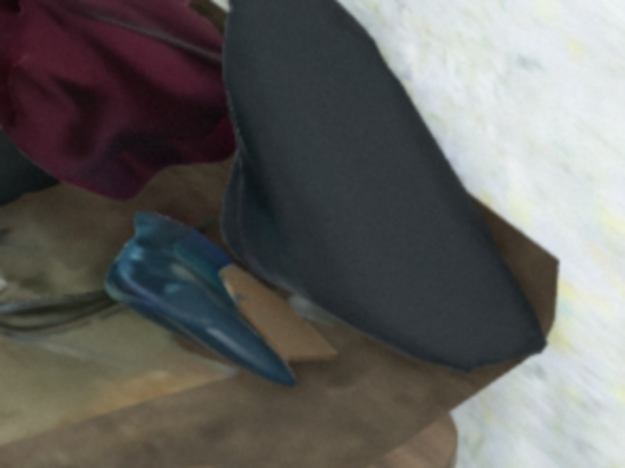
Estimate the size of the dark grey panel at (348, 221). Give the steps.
Real span ≈ 24.8 cm
Edges: (226, 19), (435, 363)
Span in pixels = √((435 - 226)² + (363 - 19)²) = 403 px
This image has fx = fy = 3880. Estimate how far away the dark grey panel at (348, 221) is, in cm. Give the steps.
Distance = focal length · real span / span in pixels = 3880 · 24.8 / 403 = 238.8 cm
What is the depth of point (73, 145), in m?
2.424
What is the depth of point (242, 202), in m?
2.425
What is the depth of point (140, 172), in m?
2.438
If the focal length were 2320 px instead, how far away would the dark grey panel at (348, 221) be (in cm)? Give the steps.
Distance = focal length · real span / span in pixels = 2320 · 24.8 / 403 = 142.8 cm
